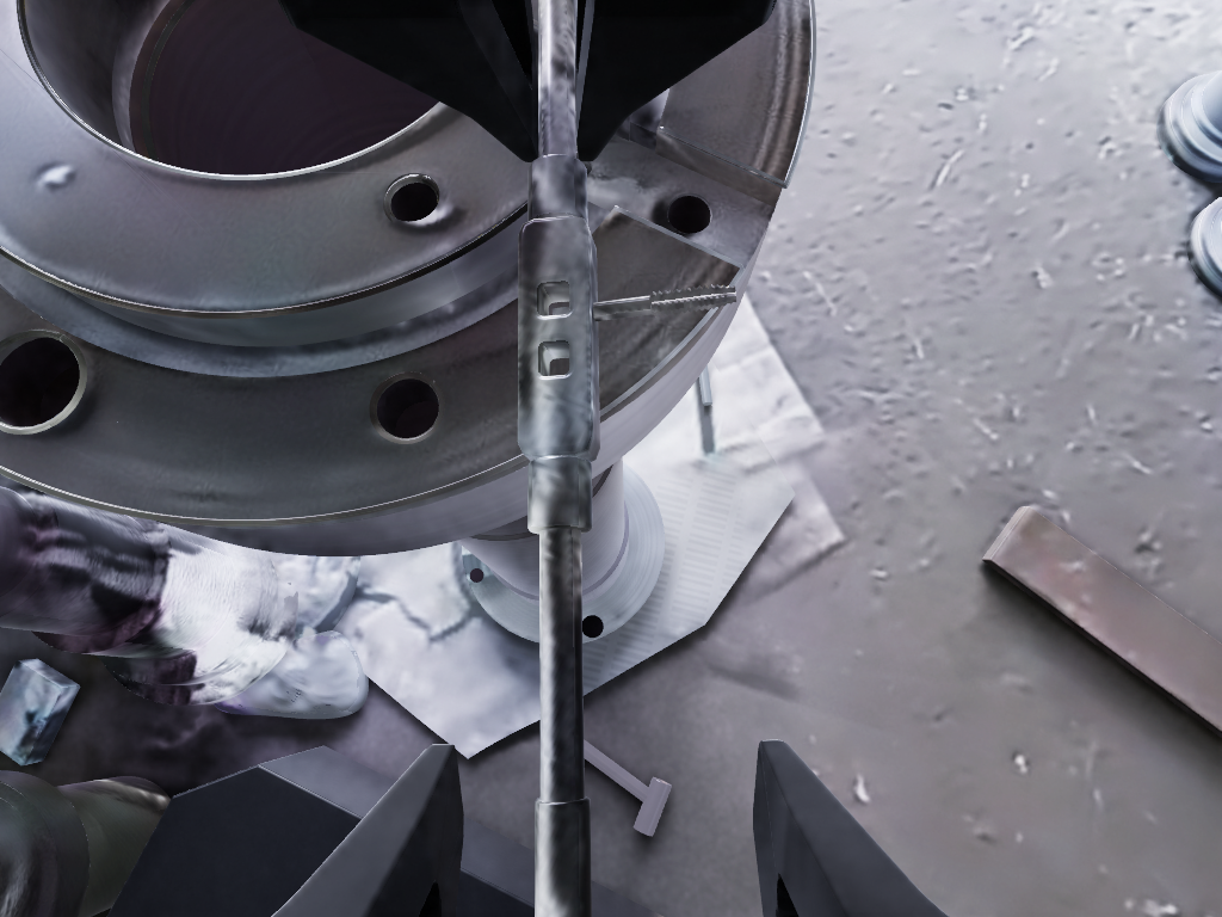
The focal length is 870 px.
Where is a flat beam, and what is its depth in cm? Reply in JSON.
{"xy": [1165, 659], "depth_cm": 110.2}
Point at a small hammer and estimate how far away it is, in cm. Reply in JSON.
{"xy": [650, 794], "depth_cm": 106.3}
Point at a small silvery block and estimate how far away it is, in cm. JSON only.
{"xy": [24, 717], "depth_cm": 107.3}
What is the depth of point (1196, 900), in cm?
106.0
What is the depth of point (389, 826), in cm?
8.3
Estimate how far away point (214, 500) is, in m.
0.20
